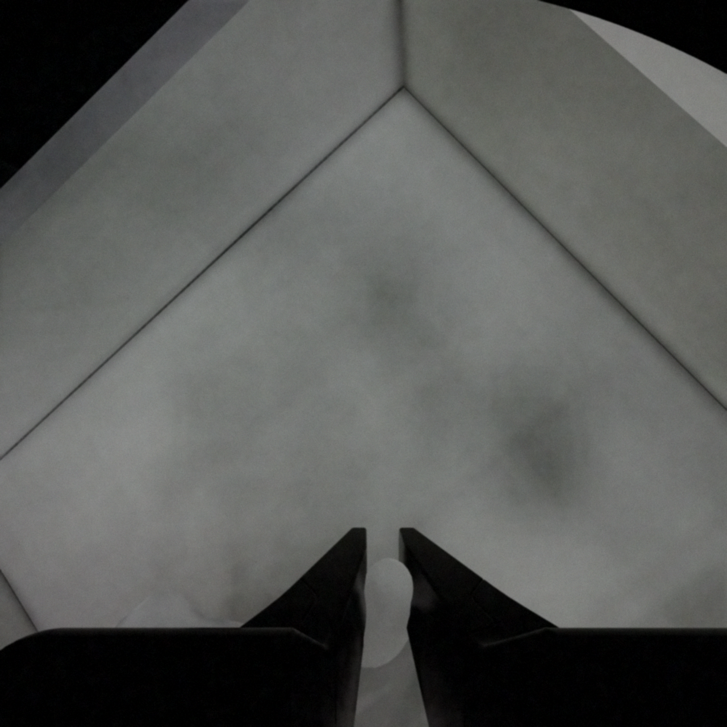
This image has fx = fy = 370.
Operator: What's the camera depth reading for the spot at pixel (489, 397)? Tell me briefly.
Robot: Somewhere near 0.165 m.
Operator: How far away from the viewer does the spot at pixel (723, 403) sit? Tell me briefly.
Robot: It's about 0.150 m away.
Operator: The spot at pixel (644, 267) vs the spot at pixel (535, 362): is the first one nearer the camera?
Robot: yes
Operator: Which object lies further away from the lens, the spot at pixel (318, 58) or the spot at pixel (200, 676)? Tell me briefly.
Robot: The farther one is the spot at pixel (318, 58).
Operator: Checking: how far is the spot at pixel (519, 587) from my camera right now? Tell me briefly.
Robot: Estimated at 0.159 m.
